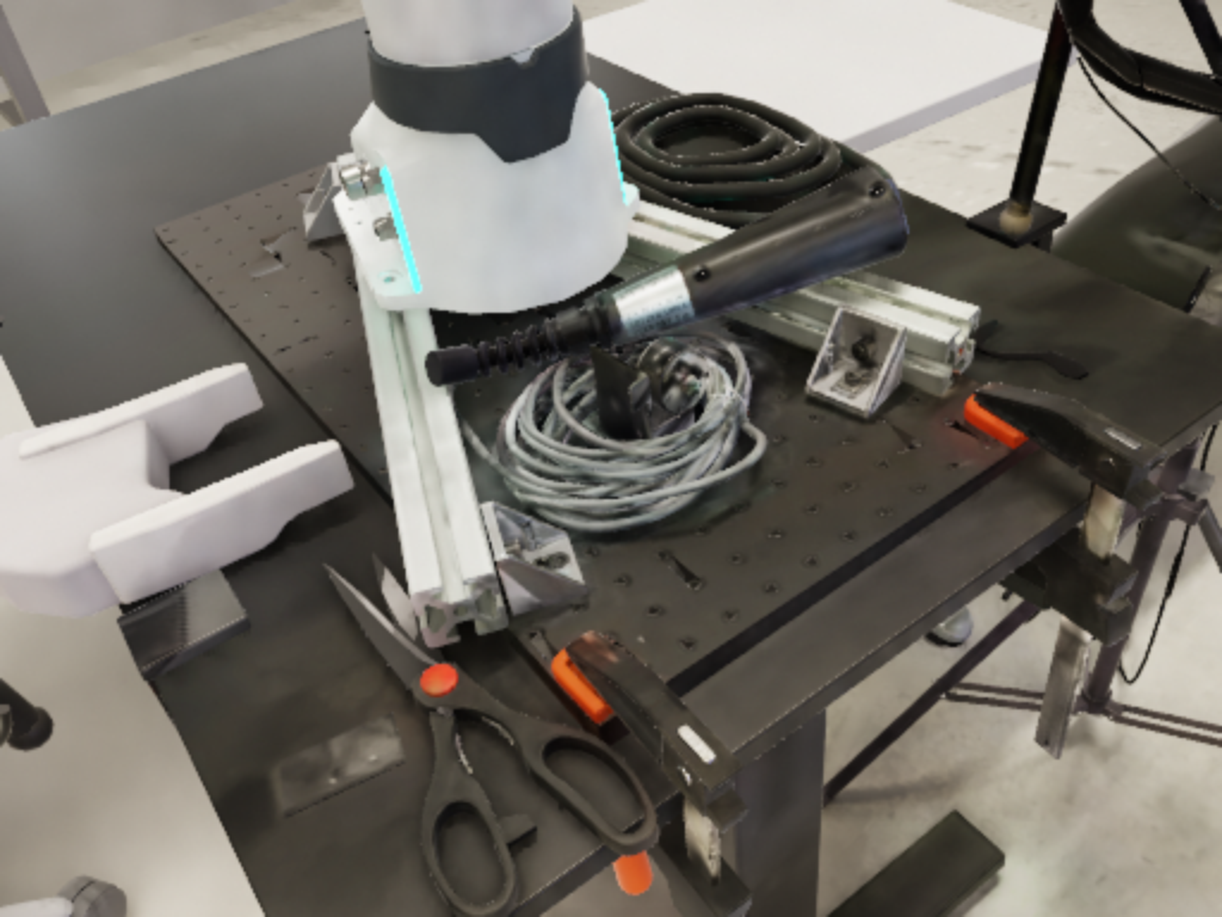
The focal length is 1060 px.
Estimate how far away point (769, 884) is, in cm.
75.6
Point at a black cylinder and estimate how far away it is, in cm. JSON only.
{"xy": [815, 232], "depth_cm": 57.0}
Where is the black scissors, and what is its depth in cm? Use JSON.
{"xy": [442, 703], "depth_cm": 46.3}
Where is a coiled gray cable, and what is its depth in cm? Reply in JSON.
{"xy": [669, 481], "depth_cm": 53.0}
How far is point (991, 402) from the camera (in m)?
0.556
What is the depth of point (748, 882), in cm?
73.1
